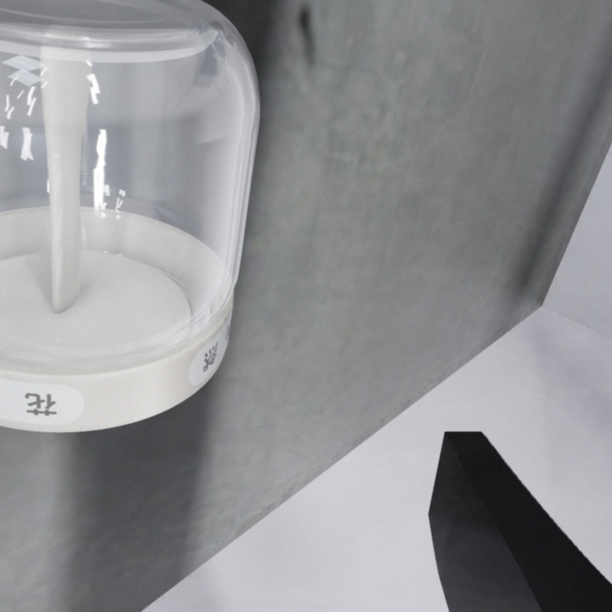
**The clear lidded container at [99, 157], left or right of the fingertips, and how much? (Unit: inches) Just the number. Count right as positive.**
-0.6

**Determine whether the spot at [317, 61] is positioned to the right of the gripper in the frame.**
yes

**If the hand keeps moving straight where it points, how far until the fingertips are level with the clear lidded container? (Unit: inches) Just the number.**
1.1

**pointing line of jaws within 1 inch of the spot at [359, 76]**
no

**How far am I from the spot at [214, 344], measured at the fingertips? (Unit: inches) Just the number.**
1.9

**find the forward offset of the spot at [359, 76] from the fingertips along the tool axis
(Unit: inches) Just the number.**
8.7

